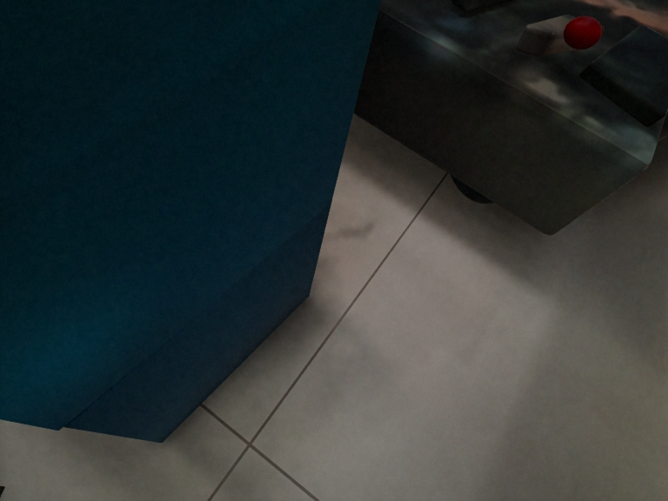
[INFO] 3D distance between the blue block @ (238, 315) and the point at (339, 140) (meters): 0.113
[INFO] the point at (469, 73) camera distance (meters): 0.268
[INFO] distance from camera to the point at (37, 281) (meters): 0.088
[INFO] nearer the camera, the point at (339, 140) or the blue block @ (238, 315): point at (339, 140)
[INFO] larger camera distance the point at (464, 133) or the point at (201, 110): point at (464, 133)
[INFO] the point at (664, 30) distance from viewpoint (meters): 0.323
[INFO] estimated depth of the point at (601, 101) (meters): 0.263
[INFO] the point at (601, 101) / the point at (37, 281) distance (meters): 0.321
